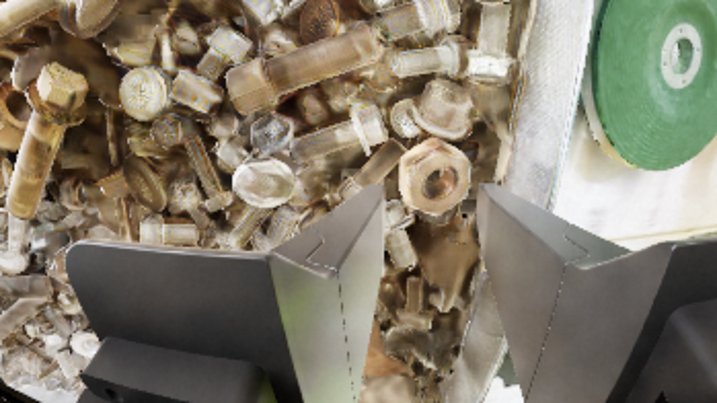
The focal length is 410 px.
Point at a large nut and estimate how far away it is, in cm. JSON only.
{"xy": [459, 173], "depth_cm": 11.5}
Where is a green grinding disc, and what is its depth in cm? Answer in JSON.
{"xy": [646, 112], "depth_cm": 13.9}
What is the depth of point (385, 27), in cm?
10.1
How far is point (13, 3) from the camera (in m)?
0.060
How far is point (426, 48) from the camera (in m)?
0.115
